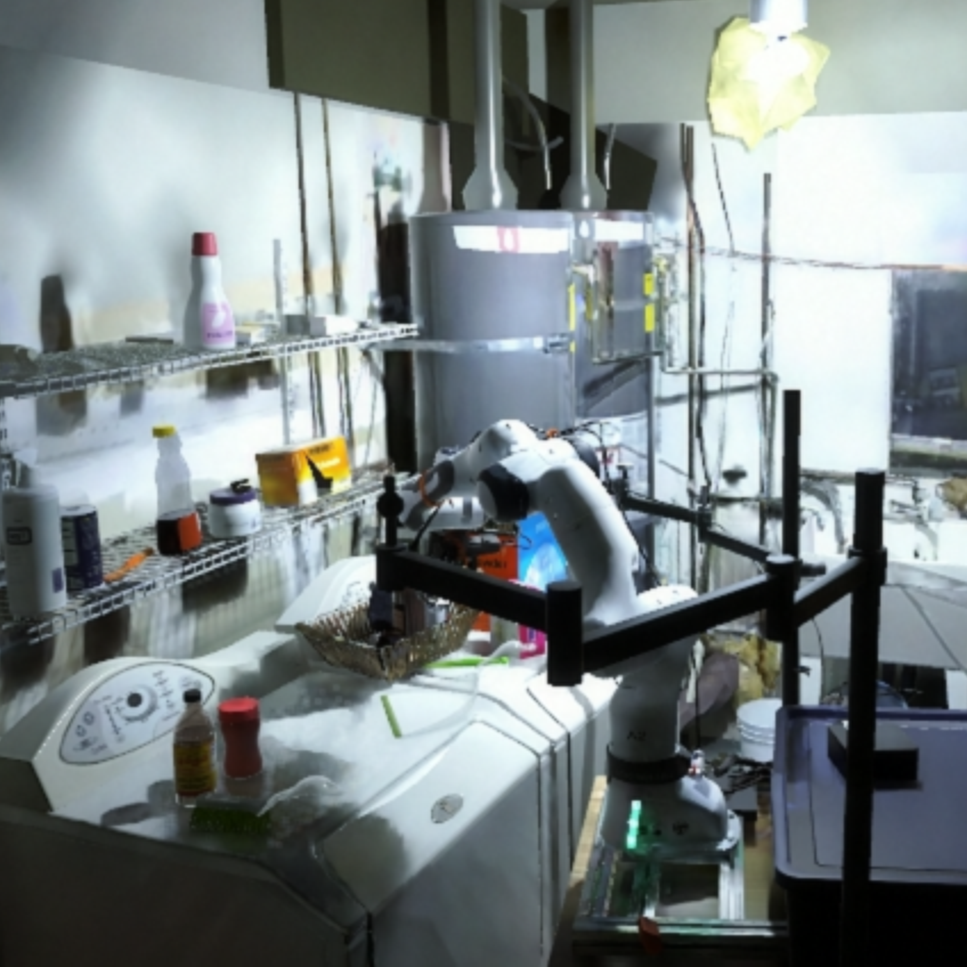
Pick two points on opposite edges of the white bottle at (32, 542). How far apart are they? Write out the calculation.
Actual span ≈ 26.6 cm
Endpoints: (25, 449), (38, 615)
Span in the image = √((38 - 25)² + (615 - 449)²) = 167 px
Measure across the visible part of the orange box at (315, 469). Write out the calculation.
Actual span ≈ 20.2 cm
Endpoints: (260, 481), (348, 463)
Span in the image = √((348 - 260)² + (481 - 463)²) = 90 px
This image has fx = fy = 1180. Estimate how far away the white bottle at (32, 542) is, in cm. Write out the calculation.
Distance = focal length × actual span / span in the image = 1180 × 26.6 / 167 = 188.0 cm
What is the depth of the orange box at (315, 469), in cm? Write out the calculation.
Distance = focal length × actual span / span in the image = 1180 × 20.2 / 90 = 264.8 cm
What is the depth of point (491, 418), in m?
3.22
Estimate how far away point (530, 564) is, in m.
2.73
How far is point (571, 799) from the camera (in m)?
2.40
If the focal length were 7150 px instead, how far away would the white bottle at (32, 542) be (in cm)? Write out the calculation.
Distance = focal length × actual span / span in the image = 7150 × 26.6 / 167 = 1138.9 cm
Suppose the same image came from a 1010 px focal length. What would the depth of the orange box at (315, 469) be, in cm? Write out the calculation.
Distance = focal length × actual span / span in the image = 1010 × 20.2 / 90 = 226.7 cm
